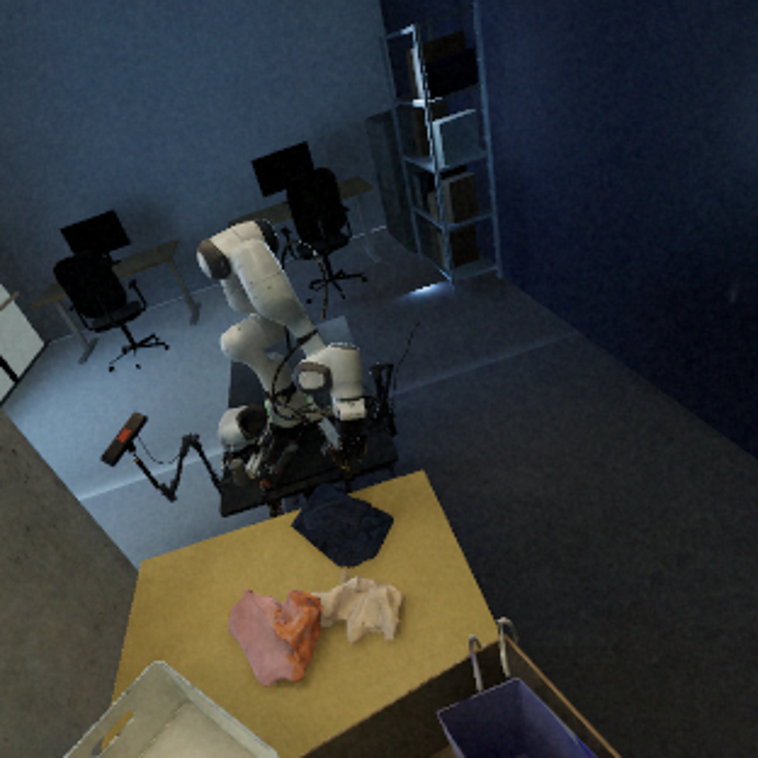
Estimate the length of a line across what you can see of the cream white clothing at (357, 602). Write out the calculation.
Physical span ≈ 13.9 cm
Edges: (347, 635), (365, 578)
Span in the image = √((365 - 347)² + (635 - 578)²) = 60 px
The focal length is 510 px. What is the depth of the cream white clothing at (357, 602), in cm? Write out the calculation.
Distance from the camera = focal length · physical span / span in the image = 510 · 13.9 / 60 = 118.2 cm
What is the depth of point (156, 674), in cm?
106.1
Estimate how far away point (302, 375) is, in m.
1.29
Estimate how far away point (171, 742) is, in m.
1.07
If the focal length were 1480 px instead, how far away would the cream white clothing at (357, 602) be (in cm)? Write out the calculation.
Distance from the camera = focal length · physical span / span in the image = 1480 · 13.9 / 60 = 342.9 cm
